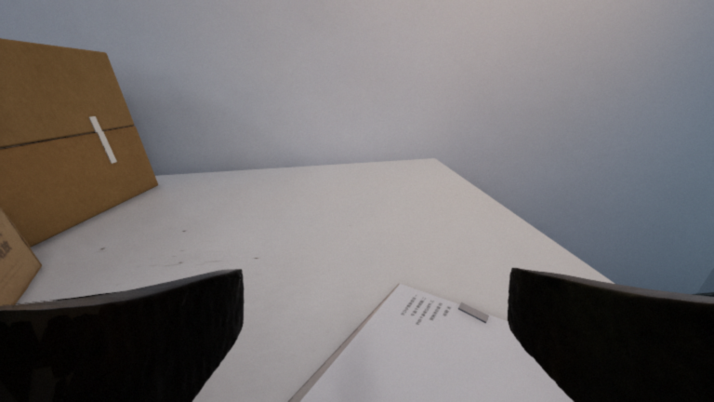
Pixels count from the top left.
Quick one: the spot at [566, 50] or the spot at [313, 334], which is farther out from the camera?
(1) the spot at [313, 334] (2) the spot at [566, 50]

(2) the spot at [566, 50]

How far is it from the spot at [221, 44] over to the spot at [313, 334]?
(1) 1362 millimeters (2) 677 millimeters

(2) 677 millimeters

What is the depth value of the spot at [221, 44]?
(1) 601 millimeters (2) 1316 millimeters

(1) 601 millimeters

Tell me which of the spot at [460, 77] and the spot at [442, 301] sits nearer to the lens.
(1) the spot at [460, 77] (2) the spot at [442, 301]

(2) the spot at [442, 301]

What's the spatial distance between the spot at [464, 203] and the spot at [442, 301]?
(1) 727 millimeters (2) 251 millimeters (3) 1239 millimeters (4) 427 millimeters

(2) 251 millimeters

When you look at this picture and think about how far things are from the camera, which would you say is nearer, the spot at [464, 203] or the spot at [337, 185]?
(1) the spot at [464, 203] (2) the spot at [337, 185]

(1) the spot at [464, 203]

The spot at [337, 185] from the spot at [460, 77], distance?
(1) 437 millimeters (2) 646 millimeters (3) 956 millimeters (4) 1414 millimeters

(1) 437 millimeters

